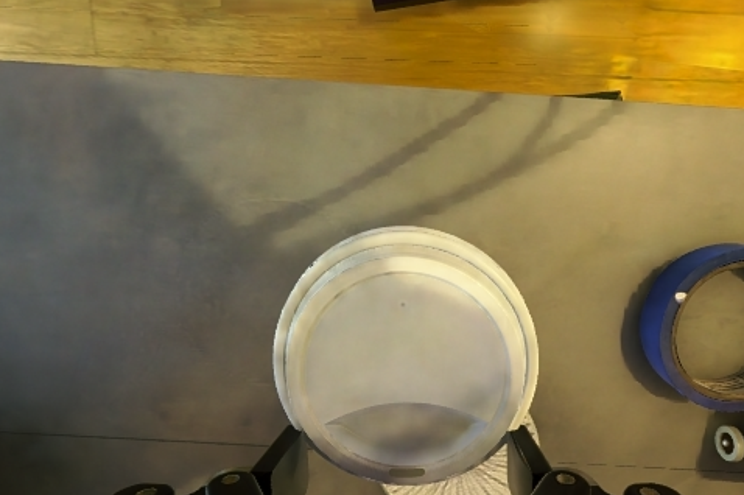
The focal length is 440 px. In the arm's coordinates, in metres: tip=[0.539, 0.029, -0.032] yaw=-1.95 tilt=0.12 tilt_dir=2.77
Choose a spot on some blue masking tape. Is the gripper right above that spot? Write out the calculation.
Blue masking tape: at (659, 340)
Going straight down, the gripper lands at: (410, 387)
Offset right in the image ≈ 0.136 m
Offset up in the image ≈ 0.013 m
Image right, in the arm's axes = (cos(yaw), sin(yaw)) = (cos(-1.95), sin(-1.95)) = (-0.370, -0.929)
Image up, in the arm's axes = (-sin(yaw), cos(yaw)) = (0.929, -0.370)
Move = offset right × image right + offset up × image up = 0.136 × (-0.370, -0.929) + 0.013 × (0.929, -0.370) = (-0.038, -0.131) m
Goal = tip + move = (0.539, 0.029) + (-0.038, -0.131) = (0.501, -0.102) m
Distance to move = √((-0.038)² + (-0.131)²) = 0.136 m
Lined up (within 0.02 m)? 0.136 ≥ 0.02, so no
